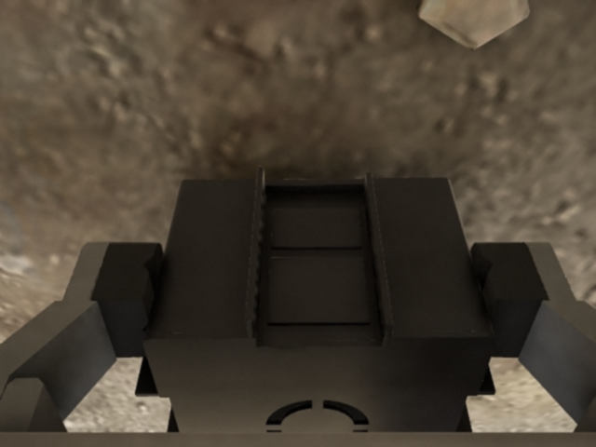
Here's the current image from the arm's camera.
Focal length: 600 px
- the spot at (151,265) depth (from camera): 0.117 metres
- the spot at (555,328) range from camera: 0.107 metres
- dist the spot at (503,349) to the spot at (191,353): 0.061 metres
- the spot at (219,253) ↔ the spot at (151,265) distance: 0.014 metres
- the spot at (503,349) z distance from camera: 0.118 metres
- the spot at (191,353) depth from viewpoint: 0.111 metres
